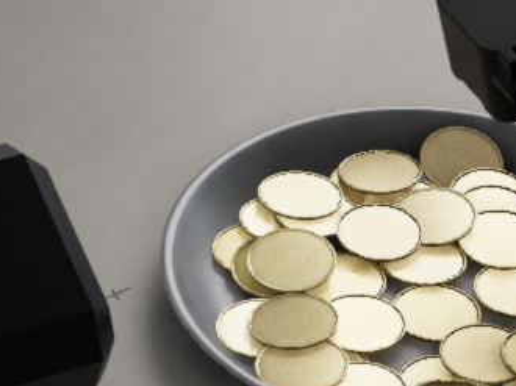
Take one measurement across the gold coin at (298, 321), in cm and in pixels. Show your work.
True size ≈ 3.3 cm
Edges: (247, 321), (338, 321)
Apparent size = 338 − 247 = 91 px
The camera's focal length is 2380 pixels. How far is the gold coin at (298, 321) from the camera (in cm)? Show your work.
Depth = focal length × true size / apparent size = 2380 × 3.3 / 91 = 86.3 cm
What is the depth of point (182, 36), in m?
1.022
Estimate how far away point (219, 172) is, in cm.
92.1
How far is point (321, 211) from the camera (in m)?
0.918
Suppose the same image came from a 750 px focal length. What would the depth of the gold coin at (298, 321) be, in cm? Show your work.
Depth = focal length × true size / apparent size = 750 × 3.3 / 91 = 27.2 cm
